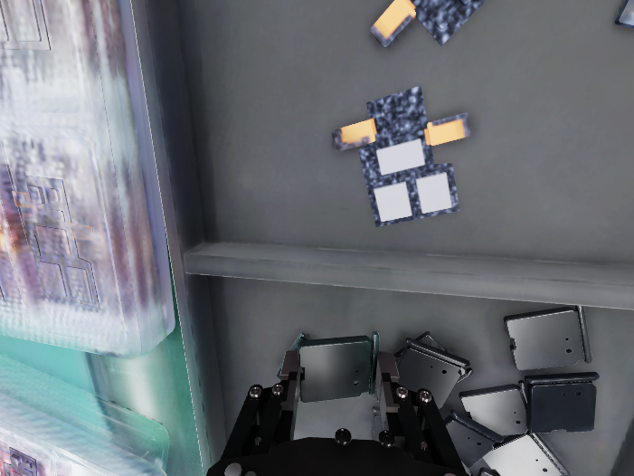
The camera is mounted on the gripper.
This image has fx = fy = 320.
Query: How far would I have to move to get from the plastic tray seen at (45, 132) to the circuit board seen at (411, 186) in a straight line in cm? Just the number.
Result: 22.6
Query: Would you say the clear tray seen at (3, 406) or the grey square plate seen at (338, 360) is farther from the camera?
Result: clear tray
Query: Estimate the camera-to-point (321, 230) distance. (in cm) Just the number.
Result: 20.7
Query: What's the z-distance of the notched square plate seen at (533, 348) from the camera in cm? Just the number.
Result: 19.4
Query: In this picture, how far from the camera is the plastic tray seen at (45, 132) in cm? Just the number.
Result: 20.4
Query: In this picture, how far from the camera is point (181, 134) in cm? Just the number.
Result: 19.8
